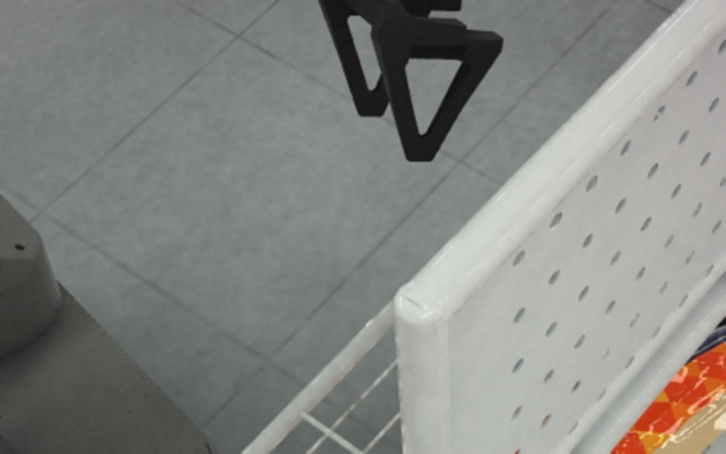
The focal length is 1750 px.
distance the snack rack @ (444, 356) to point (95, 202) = 1.91 metres.
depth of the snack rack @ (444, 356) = 0.44 metres.
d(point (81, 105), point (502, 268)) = 2.00 metres.
